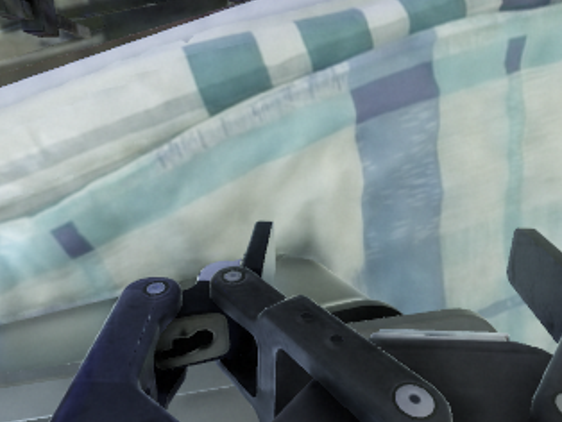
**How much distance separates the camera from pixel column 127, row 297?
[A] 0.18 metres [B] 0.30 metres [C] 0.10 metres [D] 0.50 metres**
[C] 0.10 metres

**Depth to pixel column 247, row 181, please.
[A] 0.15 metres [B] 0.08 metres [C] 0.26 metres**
[C] 0.26 metres

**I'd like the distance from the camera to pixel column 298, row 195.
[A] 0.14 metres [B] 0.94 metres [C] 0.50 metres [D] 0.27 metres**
[D] 0.27 metres

